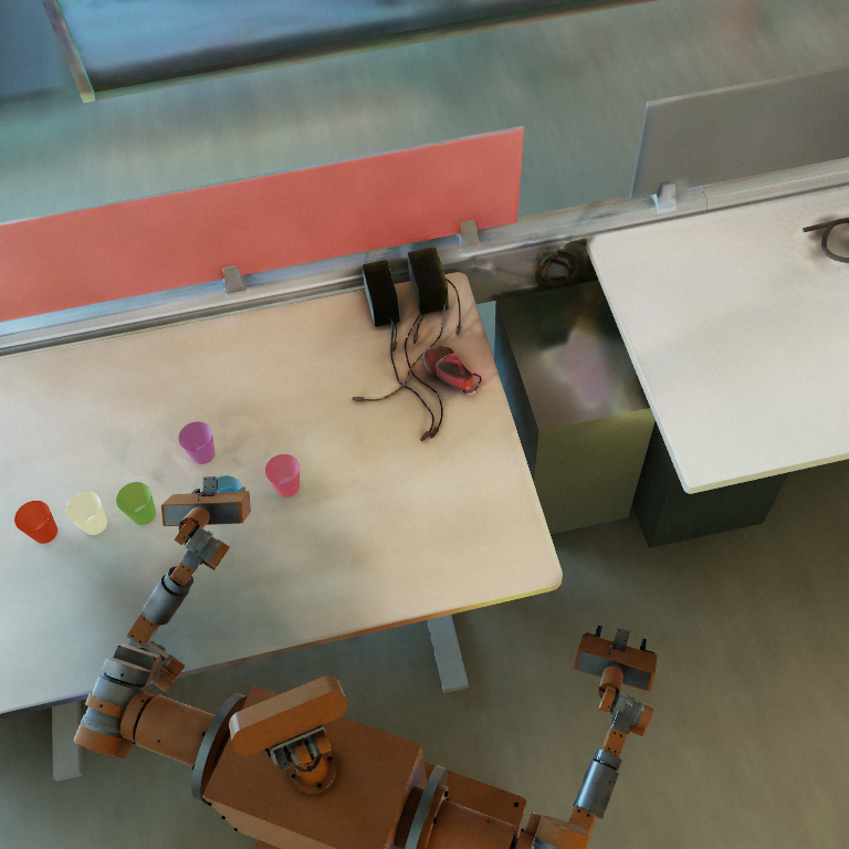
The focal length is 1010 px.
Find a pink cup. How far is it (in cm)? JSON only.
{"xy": [282, 480], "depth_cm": 228.7}
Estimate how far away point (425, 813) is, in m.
1.418
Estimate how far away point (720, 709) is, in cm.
270.5
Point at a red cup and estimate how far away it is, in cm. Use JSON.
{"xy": [44, 526], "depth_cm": 216.3}
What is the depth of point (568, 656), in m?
2.801
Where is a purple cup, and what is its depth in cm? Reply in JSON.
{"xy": [191, 439], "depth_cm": 231.7}
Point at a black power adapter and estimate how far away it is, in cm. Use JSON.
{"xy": [428, 284], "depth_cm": 244.8}
